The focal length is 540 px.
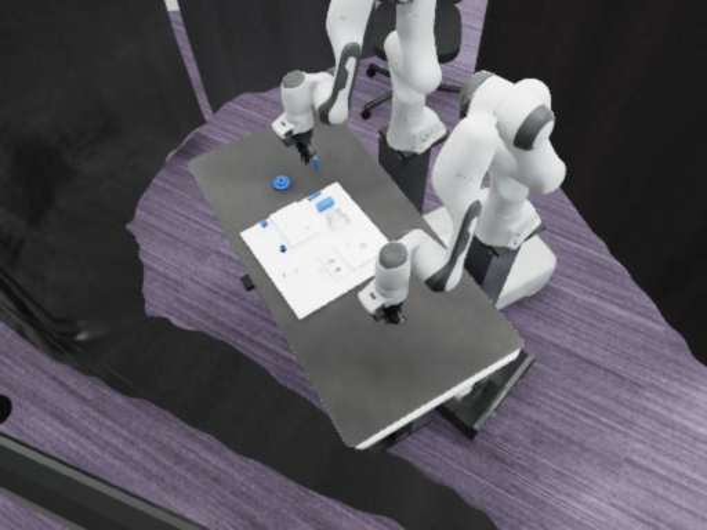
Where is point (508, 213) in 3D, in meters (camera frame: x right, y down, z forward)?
(0.462, -0.154, 1.612)

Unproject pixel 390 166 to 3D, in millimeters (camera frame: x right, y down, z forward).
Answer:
(139, -376, 2066)

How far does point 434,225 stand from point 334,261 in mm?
853

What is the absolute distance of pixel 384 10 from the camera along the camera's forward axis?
2878 mm

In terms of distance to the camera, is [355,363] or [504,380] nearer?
[355,363]

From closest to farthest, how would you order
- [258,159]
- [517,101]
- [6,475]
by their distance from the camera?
1. [6,475]
2. [517,101]
3. [258,159]

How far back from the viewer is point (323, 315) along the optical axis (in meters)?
1.635

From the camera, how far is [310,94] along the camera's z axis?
5.357 ft

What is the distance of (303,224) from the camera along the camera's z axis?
1.792 meters

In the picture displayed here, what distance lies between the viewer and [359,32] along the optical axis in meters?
1.484

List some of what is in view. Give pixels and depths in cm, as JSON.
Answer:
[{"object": "white task board", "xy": [323, 244], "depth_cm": 176.3}]

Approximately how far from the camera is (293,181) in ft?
6.287

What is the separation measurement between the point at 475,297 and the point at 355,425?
534 millimetres

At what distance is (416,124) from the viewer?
1883 millimetres

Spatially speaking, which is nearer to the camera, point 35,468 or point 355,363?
point 35,468

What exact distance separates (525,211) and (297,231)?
2.384 feet

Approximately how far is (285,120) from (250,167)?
0.316 m

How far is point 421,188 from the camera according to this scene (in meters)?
2.197
